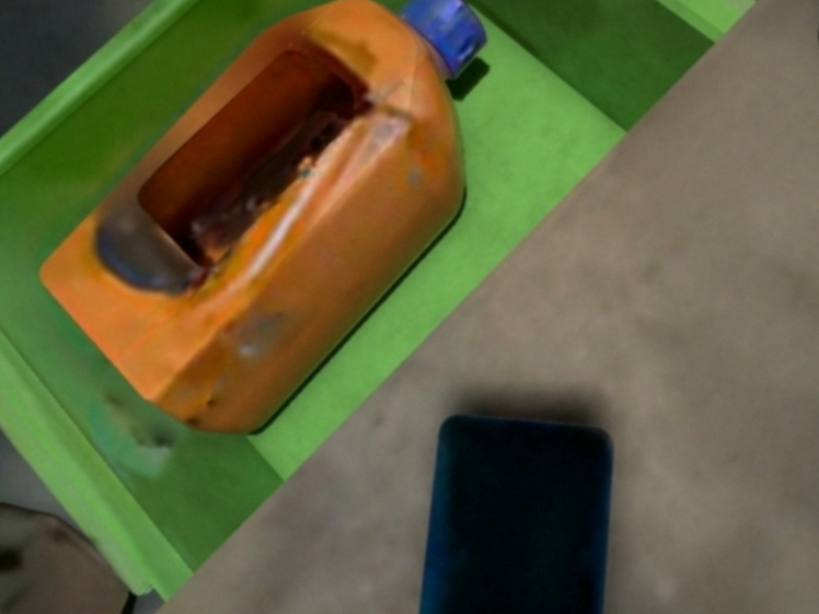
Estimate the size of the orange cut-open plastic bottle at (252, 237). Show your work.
Physical size ≈ 17.7 cm
Edge pixels: (123, 375), (430, 50)
Size in the image = √((430 − 123)² + (375 − 50)²) = 447 px
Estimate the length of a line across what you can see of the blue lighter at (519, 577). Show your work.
Physical size ≈ 2.4 cm
Edge pixels: (423, 569), (605, 586)
Size in the image = √((605 − 423)² + (586 − 569)²) = 183 px
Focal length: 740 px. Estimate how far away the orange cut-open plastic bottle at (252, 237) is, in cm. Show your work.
Distance = focal length × physical size / size in the image = 740 × 17.7 / 447 = 29.3 cm
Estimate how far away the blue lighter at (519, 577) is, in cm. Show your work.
Distance = focal length × physical size / size in the image = 740 × 2.4 / 183 = 9.7 cm
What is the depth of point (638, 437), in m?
0.129
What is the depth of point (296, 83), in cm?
35.6
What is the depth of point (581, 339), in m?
0.134
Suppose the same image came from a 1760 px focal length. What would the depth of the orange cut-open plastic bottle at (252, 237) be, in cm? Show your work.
Distance = focal length × physical size / size in the image = 1760 × 17.7 / 447 = 69.7 cm
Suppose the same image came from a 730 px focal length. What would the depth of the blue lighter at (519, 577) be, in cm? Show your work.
Distance = focal length × physical size / size in the image = 730 × 2.4 / 183 = 9.6 cm
